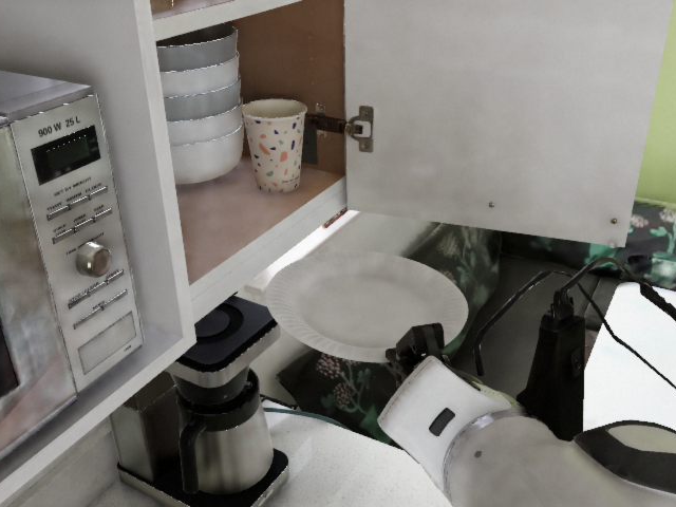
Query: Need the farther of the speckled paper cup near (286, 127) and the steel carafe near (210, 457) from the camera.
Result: The steel carafe.
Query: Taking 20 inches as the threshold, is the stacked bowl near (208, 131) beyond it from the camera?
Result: Yes.
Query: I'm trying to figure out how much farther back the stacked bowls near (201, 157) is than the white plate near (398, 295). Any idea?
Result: Approx. 5.7 inches.
